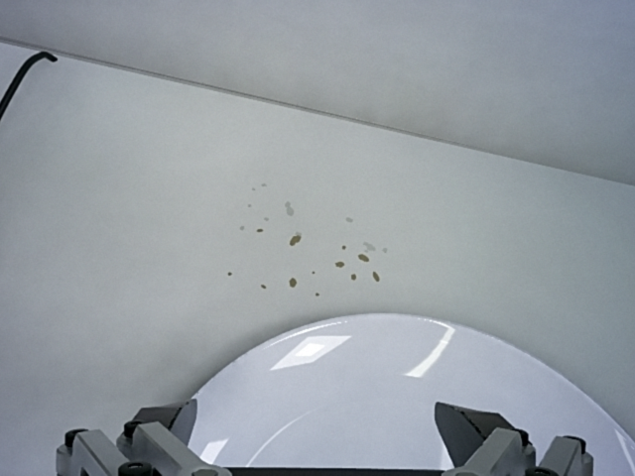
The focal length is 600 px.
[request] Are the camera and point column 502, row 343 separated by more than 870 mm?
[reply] no
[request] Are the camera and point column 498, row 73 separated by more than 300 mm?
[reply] yes
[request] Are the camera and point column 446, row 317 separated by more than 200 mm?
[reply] yes
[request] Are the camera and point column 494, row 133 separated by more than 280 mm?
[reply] yes
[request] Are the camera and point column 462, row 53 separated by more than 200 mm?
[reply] yes
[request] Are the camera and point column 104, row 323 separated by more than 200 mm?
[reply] yes
